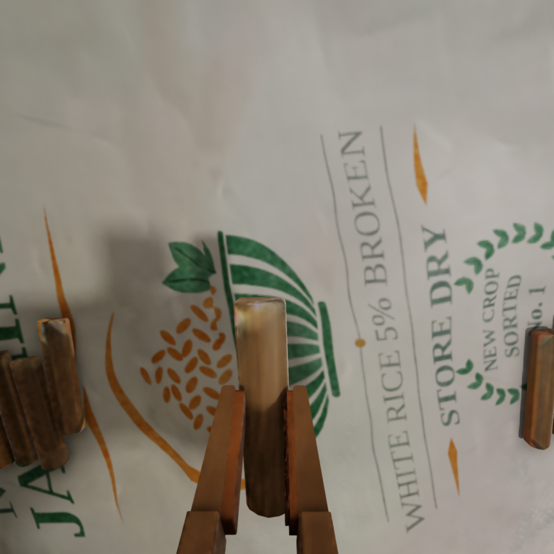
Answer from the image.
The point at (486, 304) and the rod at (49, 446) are 0.278 m apart.
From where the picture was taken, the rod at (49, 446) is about 0.211 m away.
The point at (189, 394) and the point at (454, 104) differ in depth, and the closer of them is the point at (454, 104).
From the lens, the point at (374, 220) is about 0.176 m away.
